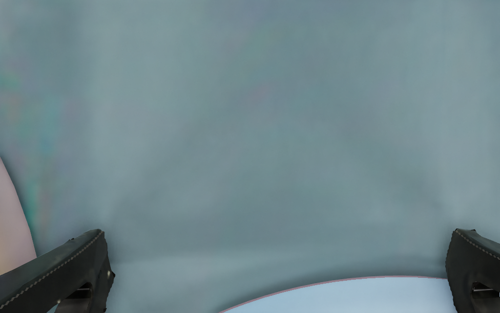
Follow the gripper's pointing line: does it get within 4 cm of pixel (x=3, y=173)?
No.
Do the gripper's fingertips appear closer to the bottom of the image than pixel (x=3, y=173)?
Yes.
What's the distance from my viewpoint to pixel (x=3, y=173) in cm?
About 10.3 cm.
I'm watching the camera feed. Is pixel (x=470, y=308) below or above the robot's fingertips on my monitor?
Below.
